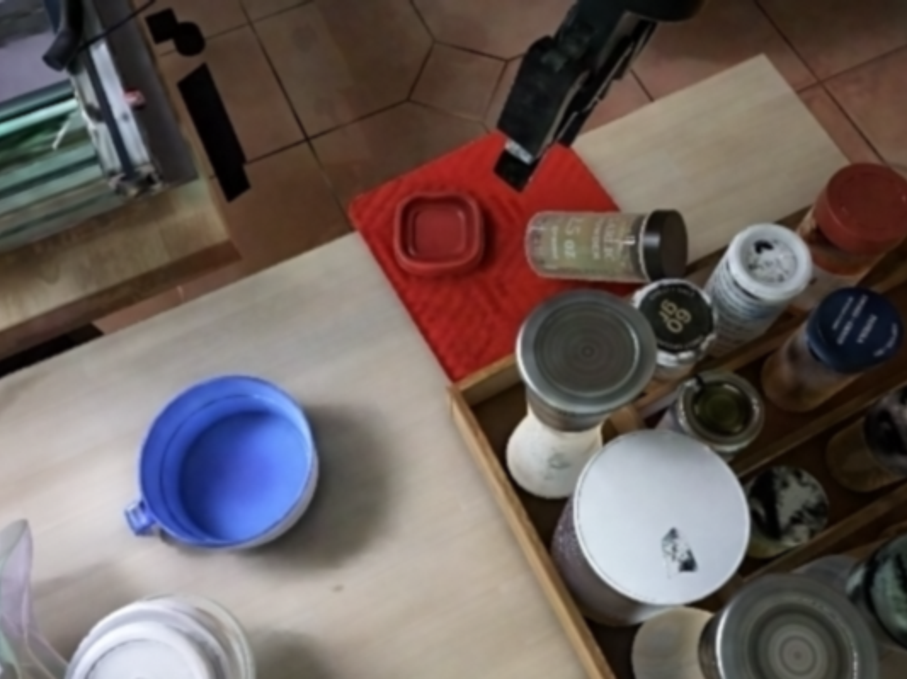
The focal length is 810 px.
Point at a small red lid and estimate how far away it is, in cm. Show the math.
Location: (456, 239)
Edge pixels: (395, 233), (483, 233)
Apparent size = 483 − 395 = 88 px
Physical size ≈ 6.6 cm
Distance from the camera = focal length × physical size ÷ apparent size = 810 × 6.6 ÷ 88 = 60.8 cm
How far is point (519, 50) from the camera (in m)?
1.828
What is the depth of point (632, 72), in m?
1.803
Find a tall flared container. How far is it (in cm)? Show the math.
Location: (594, 332)
Edge pixels: (515, 352), (607, 416)
Apparent size = √((607 − 515)² + (416 − 352)²) = 112 px
Physical size ≈ 5.1 cm
Distance from the camera = focal length × physical size ÷ apparent size = 810 × 5.1 ÷ 112 = 36.9 cm
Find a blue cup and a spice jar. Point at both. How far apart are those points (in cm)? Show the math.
Blue cup: at (257, 487), depth ≈ 54.7 cm
Spice jar: at (598, 235), depth ≈ 53.8 cm
Offset in the image plane ≈ 28.3 cm
Depth offset = 54.7 − 53.8 = 0.9 cm
Distance = √(offset in the image plane² + depth offset²) = √(28.3² + 0.9²) = 28.3 cm
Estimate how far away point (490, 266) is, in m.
0.610
